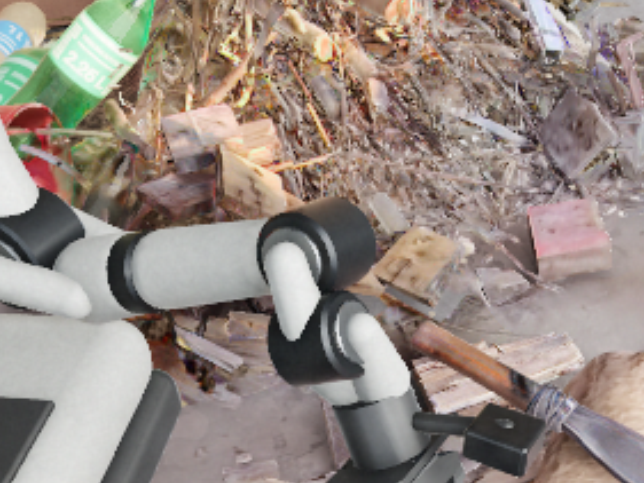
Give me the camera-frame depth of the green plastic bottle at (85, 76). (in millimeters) 1377
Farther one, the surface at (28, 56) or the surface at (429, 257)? surface at (28, 56)
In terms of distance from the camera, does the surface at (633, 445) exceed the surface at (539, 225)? No
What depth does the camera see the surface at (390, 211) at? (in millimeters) 1237
